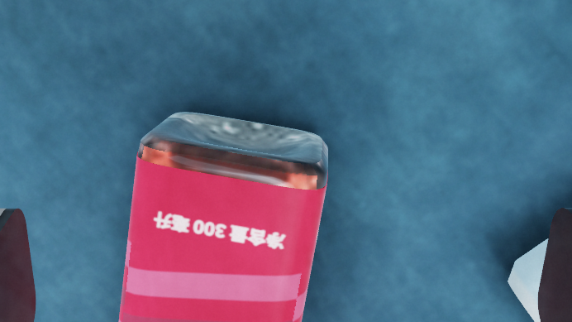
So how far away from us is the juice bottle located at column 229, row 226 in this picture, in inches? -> 8.1
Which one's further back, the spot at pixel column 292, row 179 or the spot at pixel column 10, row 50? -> spot at pixel column 10, row 50
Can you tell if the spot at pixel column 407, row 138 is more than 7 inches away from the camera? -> Yep
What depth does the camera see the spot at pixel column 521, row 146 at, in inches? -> 10.0
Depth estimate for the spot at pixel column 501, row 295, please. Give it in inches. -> 10.5
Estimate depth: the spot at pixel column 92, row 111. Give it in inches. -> 10.2
